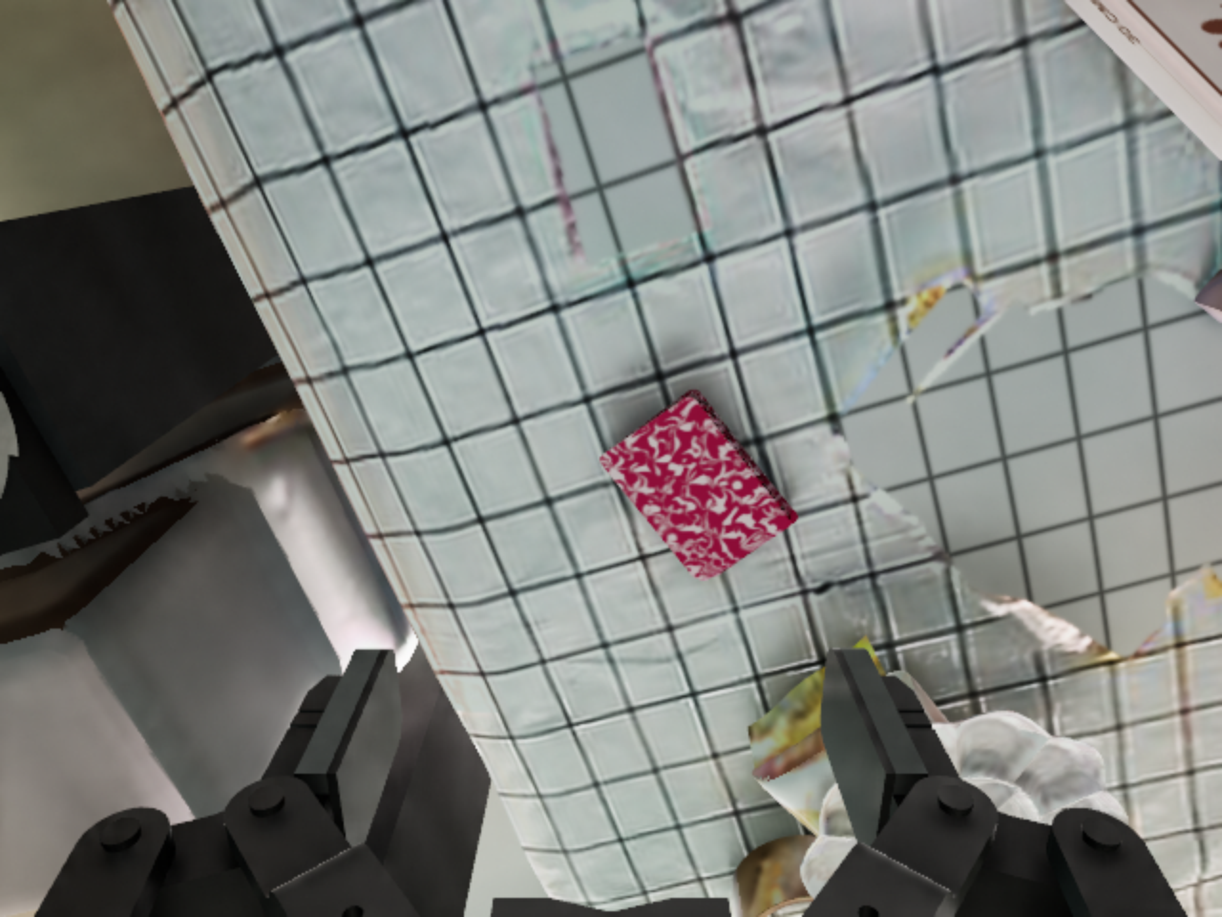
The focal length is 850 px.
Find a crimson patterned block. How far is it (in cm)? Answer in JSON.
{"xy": [673, 488], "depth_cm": 43.1}
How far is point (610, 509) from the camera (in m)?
0.455
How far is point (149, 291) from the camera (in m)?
0.557
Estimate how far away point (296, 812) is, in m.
0.123
